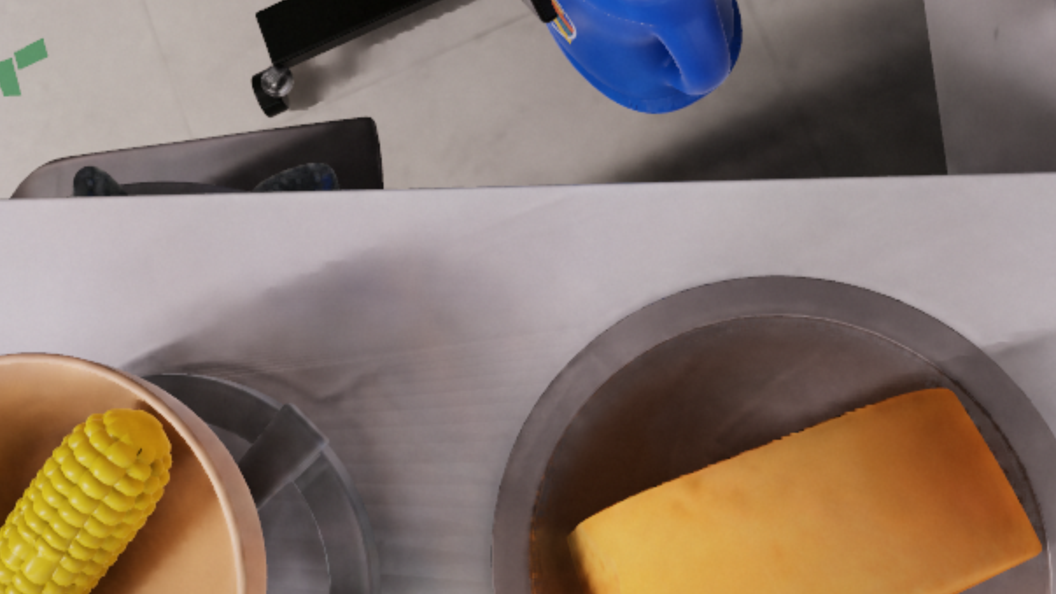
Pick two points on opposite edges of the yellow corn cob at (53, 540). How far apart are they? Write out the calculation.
Real size ≈ 3.1 cm
Edges: (12, 510), (102, 576)
Apparent size = √((102 − 12)² + (576 − 510)²) = 112 px
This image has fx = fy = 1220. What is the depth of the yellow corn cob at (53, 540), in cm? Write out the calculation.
Depth = focal length × real size / apparent size = 1220 × 3.1 / 112 = 33.8 cm
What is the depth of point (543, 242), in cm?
37.2
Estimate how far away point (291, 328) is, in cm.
38.5
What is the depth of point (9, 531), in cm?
33.0
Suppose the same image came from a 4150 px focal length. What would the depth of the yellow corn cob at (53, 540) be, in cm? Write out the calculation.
Depth = focal length × real size / apparent size = 4150 × 3.1 / 112 = 114.9 cm
